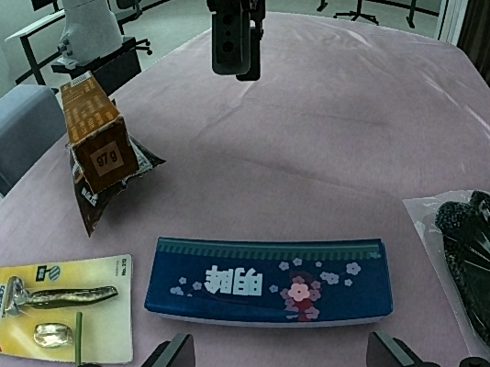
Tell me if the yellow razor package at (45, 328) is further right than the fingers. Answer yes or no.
no
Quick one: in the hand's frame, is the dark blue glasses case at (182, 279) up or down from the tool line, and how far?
up by 22 mm
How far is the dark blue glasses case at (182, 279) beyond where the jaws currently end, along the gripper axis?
47 mm
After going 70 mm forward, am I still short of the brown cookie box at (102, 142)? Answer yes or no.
no
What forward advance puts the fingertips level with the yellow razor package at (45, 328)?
31 mm
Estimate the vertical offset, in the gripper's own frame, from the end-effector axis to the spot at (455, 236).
up by 39 mm
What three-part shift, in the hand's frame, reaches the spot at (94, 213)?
left by 165 mm, up by 60 mm, forward by 87 mm
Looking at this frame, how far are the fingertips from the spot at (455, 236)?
185 mm
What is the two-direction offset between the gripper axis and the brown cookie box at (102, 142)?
left by 133 mm, up by 116 mm
